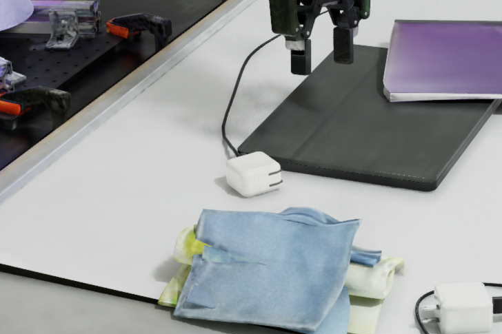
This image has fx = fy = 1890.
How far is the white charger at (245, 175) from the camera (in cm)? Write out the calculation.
Physical size ≈ 5.9 cm
Endpoints: (226, 181), (280, 166)
Size in the image = √((280 - 226)² + (181 - 166)²) = 56 px
Distance = focal length × physical size / size in the image = 1890 × 5.9 / 56 = 199.1 cm
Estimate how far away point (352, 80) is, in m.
2.12
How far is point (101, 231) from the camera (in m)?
1.86
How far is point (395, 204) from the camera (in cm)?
187.5
